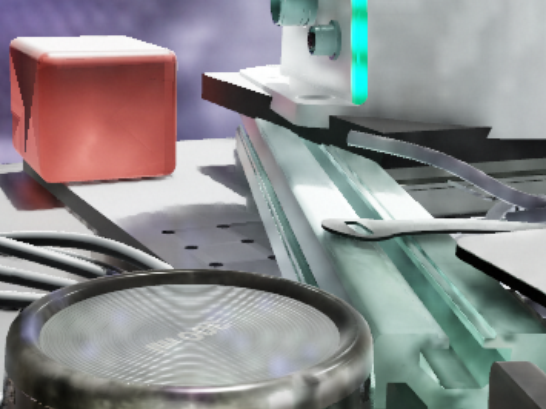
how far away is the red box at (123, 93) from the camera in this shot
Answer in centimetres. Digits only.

52.8

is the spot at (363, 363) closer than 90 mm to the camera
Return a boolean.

False

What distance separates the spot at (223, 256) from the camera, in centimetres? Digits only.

40.9

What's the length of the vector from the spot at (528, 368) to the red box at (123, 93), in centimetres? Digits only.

39.8

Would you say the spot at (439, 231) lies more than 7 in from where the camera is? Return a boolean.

True

